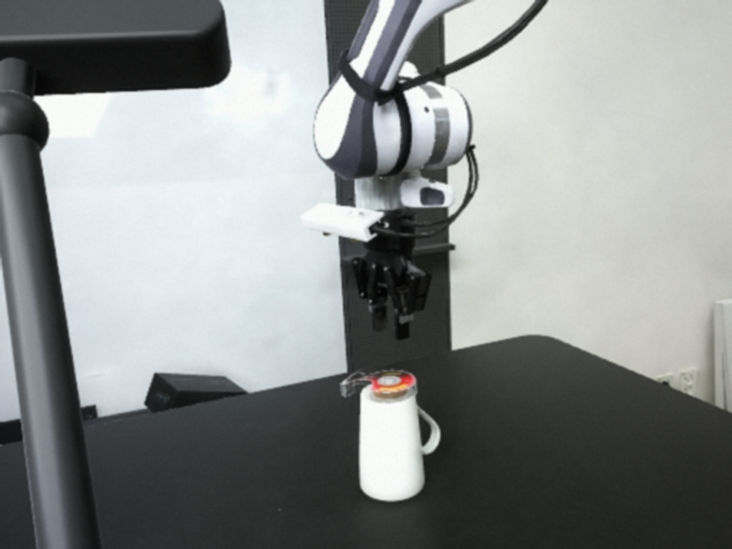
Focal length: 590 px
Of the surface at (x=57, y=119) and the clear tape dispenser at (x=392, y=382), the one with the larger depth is the surface at (x=57, y=119).
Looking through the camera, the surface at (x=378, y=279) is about 81.2 centimeters away.
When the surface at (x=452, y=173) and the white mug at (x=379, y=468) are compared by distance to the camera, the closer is the white mug at (x=379, y=468).
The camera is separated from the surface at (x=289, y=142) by 142.8 centimeters.
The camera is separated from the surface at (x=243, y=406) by 102.4 centimeters.
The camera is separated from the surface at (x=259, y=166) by 141.5 centimeters.
